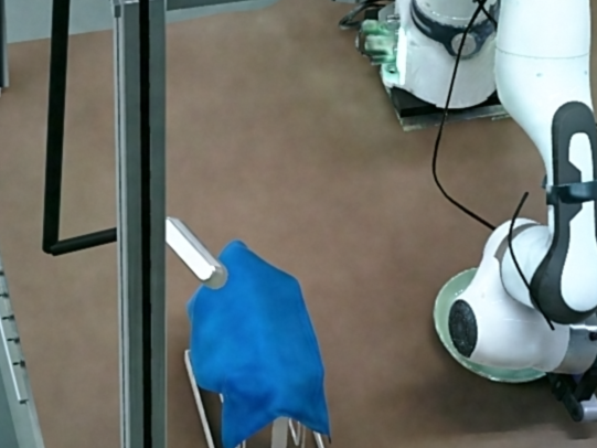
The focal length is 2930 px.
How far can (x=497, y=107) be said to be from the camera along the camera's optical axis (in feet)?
13.23

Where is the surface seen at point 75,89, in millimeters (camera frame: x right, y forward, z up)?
(-306, 4025, 184)

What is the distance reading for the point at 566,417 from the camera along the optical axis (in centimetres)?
366.0

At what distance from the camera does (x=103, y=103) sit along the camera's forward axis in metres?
4.01

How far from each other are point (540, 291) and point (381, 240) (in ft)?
1.56

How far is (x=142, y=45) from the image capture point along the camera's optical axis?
2.49 metres

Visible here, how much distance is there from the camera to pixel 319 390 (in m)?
3.47

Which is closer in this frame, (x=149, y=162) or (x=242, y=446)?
(x=149, y=162)

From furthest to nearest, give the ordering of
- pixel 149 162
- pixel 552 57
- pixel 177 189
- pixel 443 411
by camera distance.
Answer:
pixel 177 189 → pixel 443 411 → pixel 552 57 → pixel 149 162

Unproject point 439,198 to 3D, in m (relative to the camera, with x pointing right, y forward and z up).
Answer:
(0.188, 3.913, 0.035)

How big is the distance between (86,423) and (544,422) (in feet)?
1.87

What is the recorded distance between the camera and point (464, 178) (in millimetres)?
3940

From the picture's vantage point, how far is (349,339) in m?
3.73

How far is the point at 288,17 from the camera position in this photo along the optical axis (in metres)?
4.14

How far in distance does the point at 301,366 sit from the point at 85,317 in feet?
1.26

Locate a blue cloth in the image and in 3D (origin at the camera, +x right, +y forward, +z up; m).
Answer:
(273,387), at (-0.030, 3.436, -0.192)

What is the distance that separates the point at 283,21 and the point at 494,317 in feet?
2.65
